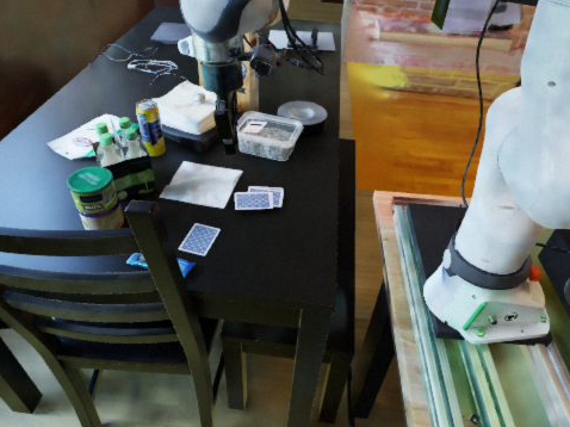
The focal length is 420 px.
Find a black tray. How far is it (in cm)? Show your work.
Position in the image: (206, 138)
Edges: (167, 137), (214, 139)
Size in pixels = √((214 − 167)² + (139 − 137)²) = 47 px
Real size ≈ 13.6 cm
Distance = focal length × real size / size in pixels = 420 × 13.6 / 47 = 121.5 cm
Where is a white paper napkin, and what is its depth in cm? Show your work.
Position in the image: (192, 187)
Edges: (171, 179), (233, 189)
Size in pixels = √((233 − 171)² + (189 − 179)²) = 63 px
Real size ≈ 16.4 cm
Distance = focal length × real size / size in pixels = 420 × 16.4 / 63 = 109.3 cm
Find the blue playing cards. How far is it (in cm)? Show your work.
Position in the image: (241, 198)
Edges: (235, 201), (270, 199)
Size in pixels = √((270 − 235)² + (201 − 199)²) = 35 px
Real size ≈ 8.7 cm
Distance = focal length × real size / size in pixels = 420 × 8.7 / 35 = 104.4 cm
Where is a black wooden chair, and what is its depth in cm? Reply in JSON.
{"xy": [74, 344], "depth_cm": 104.8}
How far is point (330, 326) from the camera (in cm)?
113.8
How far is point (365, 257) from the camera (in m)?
1.940
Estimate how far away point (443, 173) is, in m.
2.474
